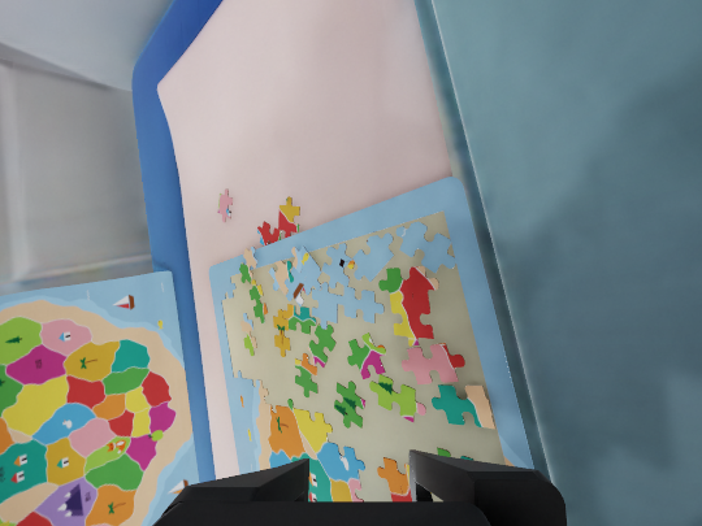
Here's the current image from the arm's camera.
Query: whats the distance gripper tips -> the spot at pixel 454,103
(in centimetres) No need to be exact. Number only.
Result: 18
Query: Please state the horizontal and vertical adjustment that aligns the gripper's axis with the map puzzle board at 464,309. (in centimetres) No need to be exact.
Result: 6 right, 7 up
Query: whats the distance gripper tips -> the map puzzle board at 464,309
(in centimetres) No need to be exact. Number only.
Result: 9
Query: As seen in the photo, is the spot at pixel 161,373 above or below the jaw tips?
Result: above
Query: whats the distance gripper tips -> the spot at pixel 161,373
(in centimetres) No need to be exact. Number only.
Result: 39
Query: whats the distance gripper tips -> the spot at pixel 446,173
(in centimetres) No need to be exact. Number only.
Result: 15
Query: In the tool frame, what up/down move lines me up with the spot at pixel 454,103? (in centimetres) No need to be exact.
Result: 17 up
